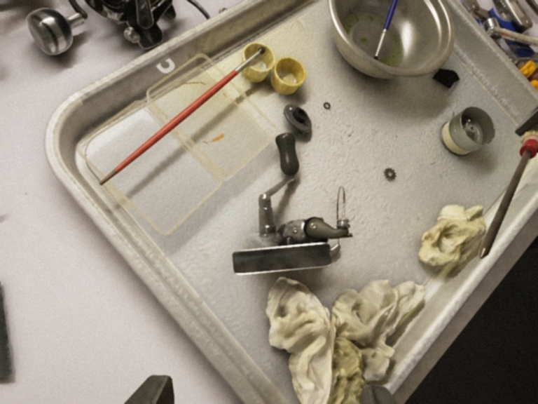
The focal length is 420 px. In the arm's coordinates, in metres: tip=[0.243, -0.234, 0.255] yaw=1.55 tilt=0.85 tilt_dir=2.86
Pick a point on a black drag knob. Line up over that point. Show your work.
Black drag knob: pixel (300, 119)
Spot straight below the gripper: (180, 352)
Error right in the image ≈ 0.078 m
Error up in the image ≈ 0.199 m
Image right, in the arm's axes = (cos(yaw), sin(yaw)) = (cos(1.55), sin(1.55)) = (0.021, 1.000)
Image up, in the arm's axes = (-sin(yaw), cos(yaw)) = (-1.000, 0.021)
Move = error right × image right + error up × image up = 0.078 × (0.021, 1.000) + 0.199 × (-1.000, 0.021) = (-0.197, 0.082) m
Goal = tip + move = (0.243, -0.234) + (-0.197, 0.082) = (0.046, -0.152) m
Length of the move = √((-0.197)² + 0.082²) = 0.213 m
Lined up before moving (within 0.02 m)? 0.213 ≥ 0.02, so no
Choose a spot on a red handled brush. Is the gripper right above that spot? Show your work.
Red handled brush: pixel (192, 106)
Spot straight below the gripper: (180, 352)
Error right in the image ≈ -0.017 m (measured in the arm's xy plane; from this camera angle, the point appears right of the landing spot)
Error up in the image ≈ 0.184 m
Image right, in the arm's axes = (cos(yaw), sin(yaw)) = (cos(1.55), sin(1.55)) = (0.021, 1.000)
Image up, in the arm's axes = (-sin(yaw), cos(yaw)) = (-1.000, 0.021)
Move = error right × image right + error up × image up = -0.017 × (0.021, 1.000) + 0.184 × (-1.000, 0.021) = (-0.184, -0.013) m
Goal = tip + move = (0.243, -0.234) + (-0.184, -0.013) = (0.059, -0.247) m
Length of the move = √((-0.184)² + (-0.013)²) = 0.184 m
Lined up (within 0.02 m)? 0.184 ≥ 0.02, so no
